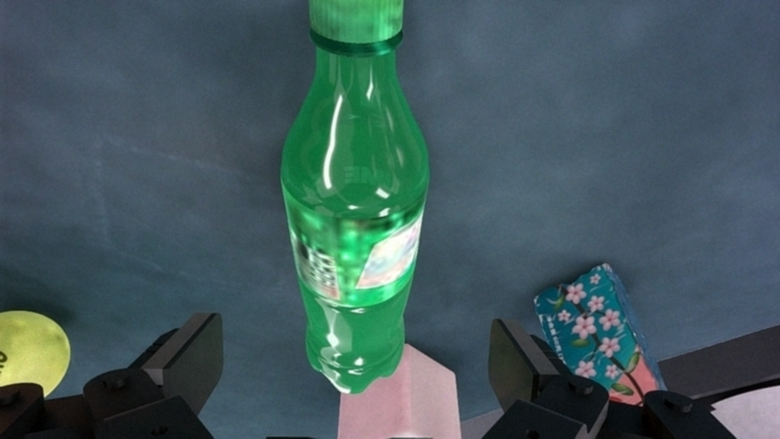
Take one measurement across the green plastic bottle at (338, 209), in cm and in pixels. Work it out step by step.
Actual span ≈ 5.7 cm
Edge pixels: (286, 208), (422, 213)
Apparent span = sqrt((422 - 286)^2 + (213 - 208)^2) = 136 px
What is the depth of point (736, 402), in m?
0.429
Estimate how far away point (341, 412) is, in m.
0.366
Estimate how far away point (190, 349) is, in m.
0.117
